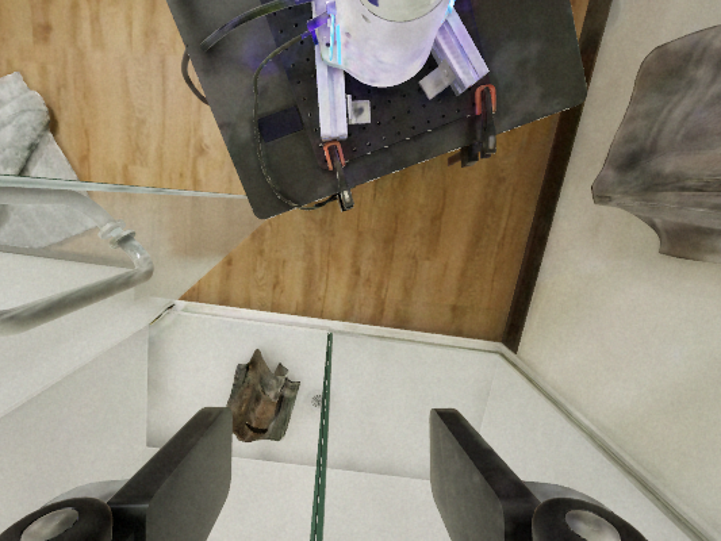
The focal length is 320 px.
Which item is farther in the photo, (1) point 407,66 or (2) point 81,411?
(2) point 81,411

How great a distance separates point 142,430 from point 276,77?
1.619 metres

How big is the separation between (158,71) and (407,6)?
1251mm

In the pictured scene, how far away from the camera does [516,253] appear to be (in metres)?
1.384

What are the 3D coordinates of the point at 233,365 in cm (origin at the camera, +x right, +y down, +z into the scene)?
(-57.1, 42.2, 138.4)

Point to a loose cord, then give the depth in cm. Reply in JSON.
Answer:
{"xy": [284, 3], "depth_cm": 42.8}

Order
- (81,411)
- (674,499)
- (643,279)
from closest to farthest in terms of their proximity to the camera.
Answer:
(674,499) → (643,279) → (81,411)

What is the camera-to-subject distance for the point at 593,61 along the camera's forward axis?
3.766 feet

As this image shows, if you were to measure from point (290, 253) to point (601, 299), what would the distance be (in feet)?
3.458

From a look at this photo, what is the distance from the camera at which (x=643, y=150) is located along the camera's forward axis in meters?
0.798

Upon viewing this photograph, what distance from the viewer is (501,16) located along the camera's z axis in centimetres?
52.4

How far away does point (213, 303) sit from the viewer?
133.4 centimetres

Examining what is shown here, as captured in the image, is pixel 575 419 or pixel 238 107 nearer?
pixel 238 107

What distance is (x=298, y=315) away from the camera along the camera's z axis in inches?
54.02

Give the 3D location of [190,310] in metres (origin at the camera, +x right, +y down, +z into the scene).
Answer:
(-0.737, 0.171, 1.324)

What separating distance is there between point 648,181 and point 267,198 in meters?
0.827

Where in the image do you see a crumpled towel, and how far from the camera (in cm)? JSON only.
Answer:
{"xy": [265, 398], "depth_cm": 130.3}

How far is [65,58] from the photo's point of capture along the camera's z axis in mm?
1108

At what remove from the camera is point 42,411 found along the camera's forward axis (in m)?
0.842
